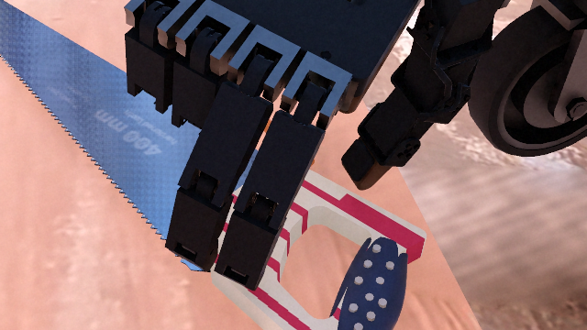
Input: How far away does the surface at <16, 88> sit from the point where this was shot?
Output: 57.1 centimetres
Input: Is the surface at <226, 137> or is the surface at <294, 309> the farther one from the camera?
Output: the surface at <294, 309>
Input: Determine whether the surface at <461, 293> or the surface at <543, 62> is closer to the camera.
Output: the surface at <461, 293>
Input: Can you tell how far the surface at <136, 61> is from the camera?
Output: 34.9 centimetres
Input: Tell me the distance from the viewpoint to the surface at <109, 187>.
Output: 48.7 centimetres
